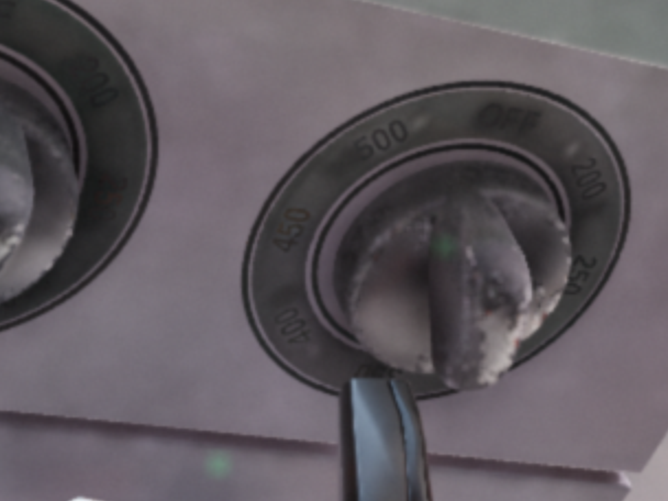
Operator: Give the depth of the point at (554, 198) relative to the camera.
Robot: Around 234 mm.
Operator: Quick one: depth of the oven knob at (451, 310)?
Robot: Maybe 216 mm.
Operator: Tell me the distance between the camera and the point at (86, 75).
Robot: It's about 199 mm away.
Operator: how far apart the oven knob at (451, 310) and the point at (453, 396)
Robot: Roughly 41 mm in a straight line.
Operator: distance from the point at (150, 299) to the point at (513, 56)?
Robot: ~61 mm
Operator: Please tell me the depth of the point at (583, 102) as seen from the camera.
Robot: Depth: 224 mm.
